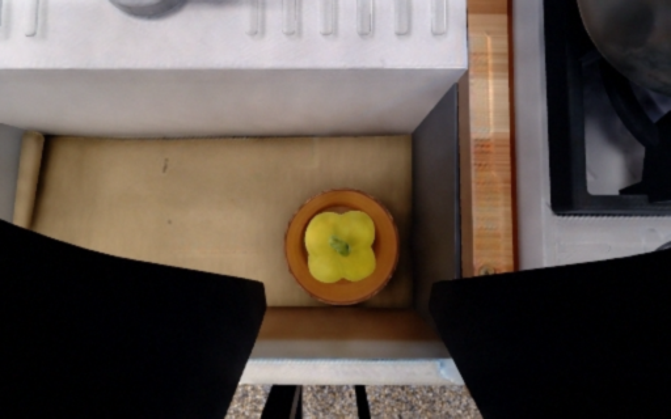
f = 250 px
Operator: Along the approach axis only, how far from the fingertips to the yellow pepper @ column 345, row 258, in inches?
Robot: 2.0 inches
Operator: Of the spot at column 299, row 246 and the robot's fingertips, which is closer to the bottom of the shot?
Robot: The robot's fingertips
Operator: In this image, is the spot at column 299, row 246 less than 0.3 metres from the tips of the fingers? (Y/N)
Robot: Y
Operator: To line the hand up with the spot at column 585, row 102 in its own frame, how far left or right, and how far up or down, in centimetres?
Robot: 10.6 centimetres to the right; 6.3 centimetres up
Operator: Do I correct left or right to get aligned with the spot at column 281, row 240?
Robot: Left
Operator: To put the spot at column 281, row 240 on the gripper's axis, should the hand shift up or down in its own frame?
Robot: Down
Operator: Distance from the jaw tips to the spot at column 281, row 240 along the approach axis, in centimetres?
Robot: 11.4 centimetres
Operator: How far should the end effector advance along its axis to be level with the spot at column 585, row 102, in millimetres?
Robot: 50 millimetres
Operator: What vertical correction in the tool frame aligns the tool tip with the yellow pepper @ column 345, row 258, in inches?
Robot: 0.8 inches down
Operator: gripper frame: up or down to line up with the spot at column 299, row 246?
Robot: Down
